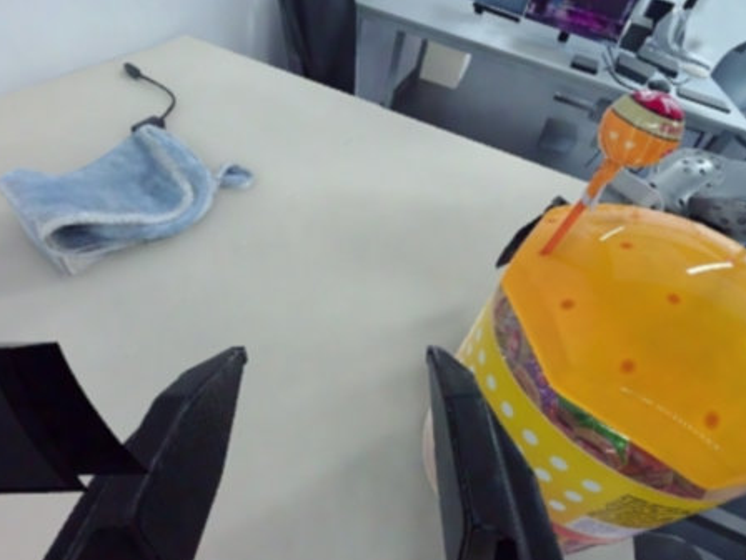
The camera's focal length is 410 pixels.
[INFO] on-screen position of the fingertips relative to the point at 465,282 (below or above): Below.
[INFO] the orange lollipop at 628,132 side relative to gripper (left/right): Right.
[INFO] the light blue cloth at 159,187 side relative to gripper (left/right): Left.
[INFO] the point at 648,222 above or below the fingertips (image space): Above.
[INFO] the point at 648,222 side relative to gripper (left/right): Right.
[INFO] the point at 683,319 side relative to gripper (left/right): Right.
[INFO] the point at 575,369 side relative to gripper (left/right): Right.
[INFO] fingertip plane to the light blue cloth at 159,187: 34 cm.
